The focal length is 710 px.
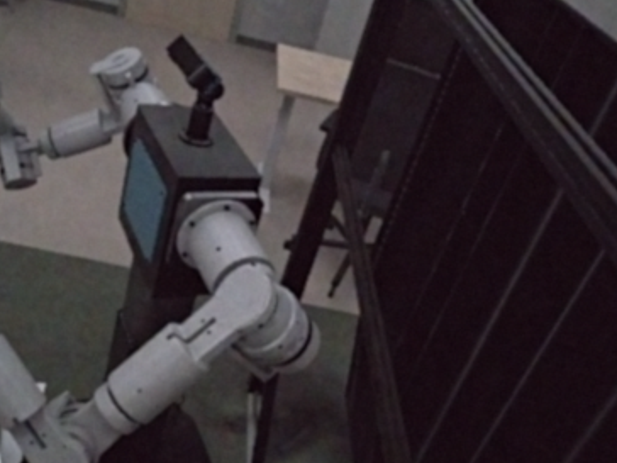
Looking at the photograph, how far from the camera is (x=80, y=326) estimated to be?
264.6 cm

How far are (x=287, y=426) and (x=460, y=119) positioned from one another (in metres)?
1.275

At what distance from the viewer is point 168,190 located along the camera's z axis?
126.6 cm

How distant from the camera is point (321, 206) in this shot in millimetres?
2175

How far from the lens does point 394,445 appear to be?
3.819ft

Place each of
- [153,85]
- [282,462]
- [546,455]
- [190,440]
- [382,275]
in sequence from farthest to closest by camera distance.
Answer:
[282,462]
[382,275]
[190,440]
[153,85]
[546,455]

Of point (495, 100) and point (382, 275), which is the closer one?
point (495, 100)

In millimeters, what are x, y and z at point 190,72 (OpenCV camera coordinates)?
(-203, -274, 1201)

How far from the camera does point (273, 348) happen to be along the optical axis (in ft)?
3.560

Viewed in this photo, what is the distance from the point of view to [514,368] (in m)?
1.371

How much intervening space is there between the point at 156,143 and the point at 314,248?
99.1cm

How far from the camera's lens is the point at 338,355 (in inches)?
116.37

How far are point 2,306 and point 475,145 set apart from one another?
184.4cm

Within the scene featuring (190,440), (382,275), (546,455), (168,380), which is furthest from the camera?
(382,275)

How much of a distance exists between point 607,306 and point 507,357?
30.7 cm

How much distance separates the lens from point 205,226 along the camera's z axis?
1.226 meters

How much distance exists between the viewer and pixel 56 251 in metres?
2.975

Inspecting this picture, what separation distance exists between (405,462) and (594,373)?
0.314m

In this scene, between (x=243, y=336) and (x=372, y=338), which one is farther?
(x=372, y=338)

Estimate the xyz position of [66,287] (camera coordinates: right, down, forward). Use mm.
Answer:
(-980, 228, 2803)

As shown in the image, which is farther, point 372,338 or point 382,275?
point 382,275

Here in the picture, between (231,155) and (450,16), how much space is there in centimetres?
46.5

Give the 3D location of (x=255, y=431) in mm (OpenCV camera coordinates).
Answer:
(-185, 680, 2430)
